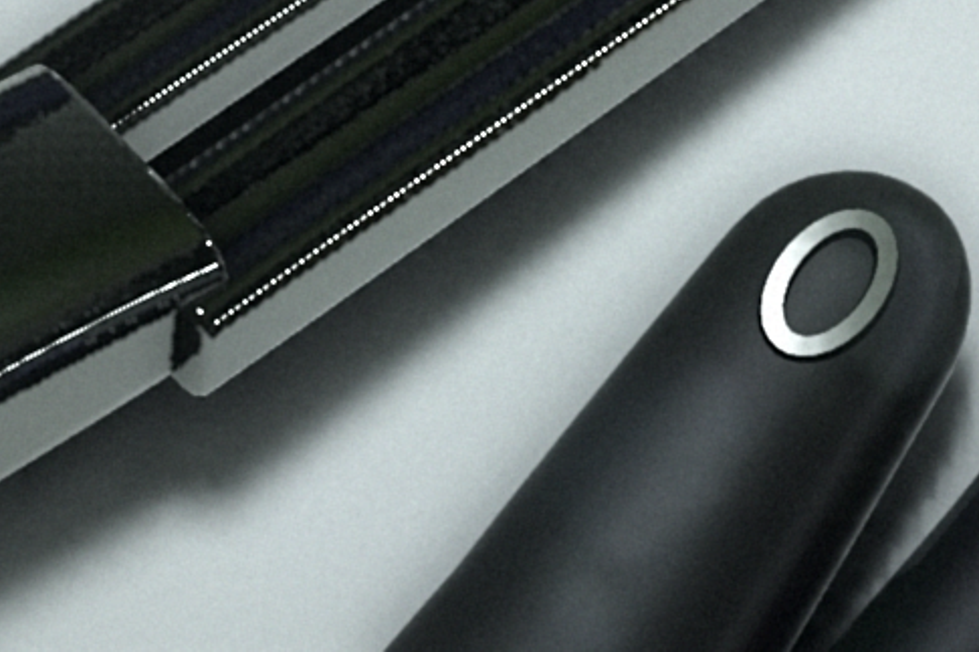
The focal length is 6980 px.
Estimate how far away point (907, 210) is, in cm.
56.8
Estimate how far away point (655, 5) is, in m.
0.578
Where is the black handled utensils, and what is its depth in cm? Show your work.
Pixel: (846, 297)
Edges: (603, 379), (837, 571)
Apparent size = sqrt((837 - 603)^2 + (571 - 379)^2) = 303 px
Real size: about 2.4 cm
Depth = focal length * real size / apparent size = 6980 * 2.4 / 303 = 55.3 cm
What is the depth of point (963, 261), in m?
0.568
